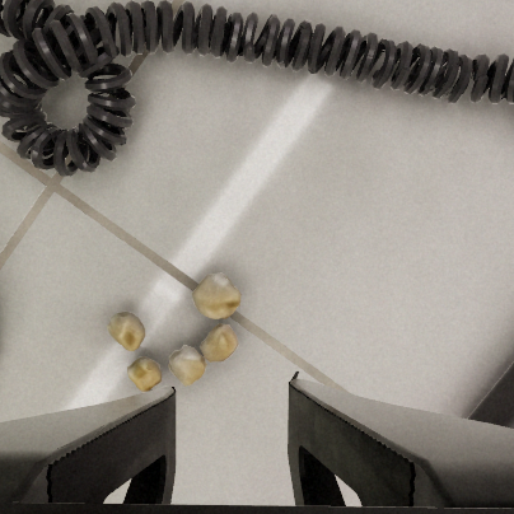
Prompt: Teleop check — nudging the hand 10 cm forward, would it still be short of the loose crown located at (127, 325)?
Response: No

Prompt: Estimate the straight-line distance from the gripper tips to the spot at pixel (257, 45). Report lengths in cm.
Response: 11.6

Prompt: left/right distance from the fingertips to the loose crown located at (127, 325)
Report lengths in cm. Count right as positive.
Response: -3.7

Prompt: Determine the left-right offset of the spot at pixel (330, 57) from the fingertips. Report lengths in cm. Positive means right.
Response: 3.0

Prompt: How far forward is the spot at pixel (330, 57), measured from the fingertips along where the gripper points in cm?
Response: 5.4

Prompt: Up or down, in the image from the gripper's camera, to point the fingers at the spot at pixel (330, 57)?
Response: up

